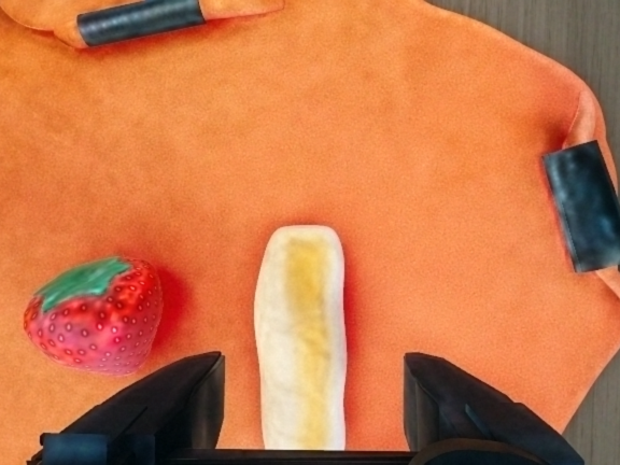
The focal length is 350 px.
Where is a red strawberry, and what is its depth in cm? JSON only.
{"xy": [93, 324], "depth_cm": 10.6}
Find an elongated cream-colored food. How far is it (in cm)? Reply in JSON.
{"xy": [300, 334], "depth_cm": 12.2}
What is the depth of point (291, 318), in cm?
12.2
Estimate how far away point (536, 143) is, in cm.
14.5
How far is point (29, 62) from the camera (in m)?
0.146
